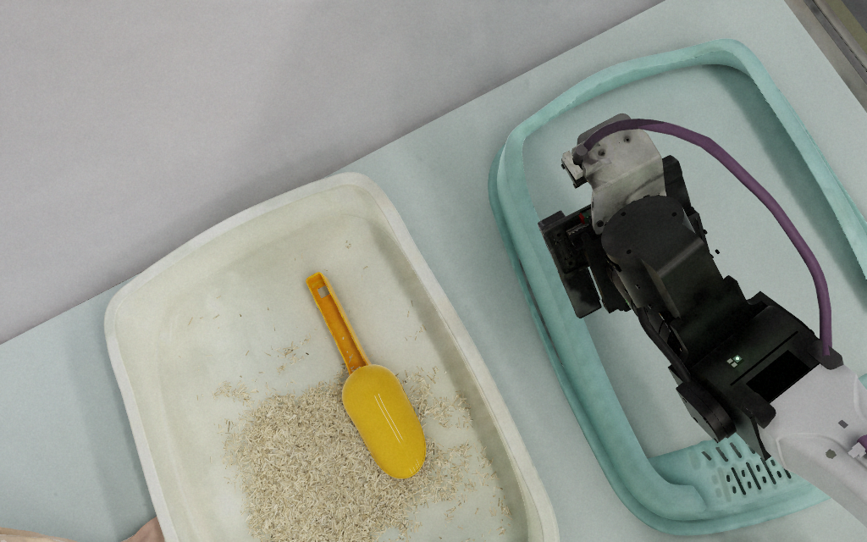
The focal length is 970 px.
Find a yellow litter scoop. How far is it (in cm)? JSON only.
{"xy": [401, 444], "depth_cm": 93.7}
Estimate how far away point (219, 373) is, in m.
1.023
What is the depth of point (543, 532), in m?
0.829
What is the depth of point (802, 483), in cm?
87.4
